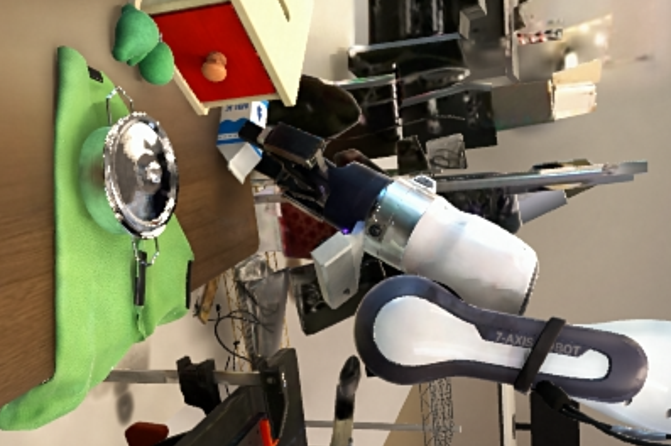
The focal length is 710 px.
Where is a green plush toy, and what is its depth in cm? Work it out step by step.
Pixel: (129, 44)
Edge pixels: (116, 27), (173, 66)
Size in the image = √((173 − 116)² + (66 − 27)²) = 69 px
Actual size ≈ 5.8 cm
Distance from the camera = focal length × actual size ÷ size in the image = 710 × 5.8 ÷ 69 = 59.7 cm
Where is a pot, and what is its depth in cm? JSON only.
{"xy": [117, 225], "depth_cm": 57.1}
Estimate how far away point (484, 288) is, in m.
0.70
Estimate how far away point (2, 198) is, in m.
0.49
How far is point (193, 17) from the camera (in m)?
0.64
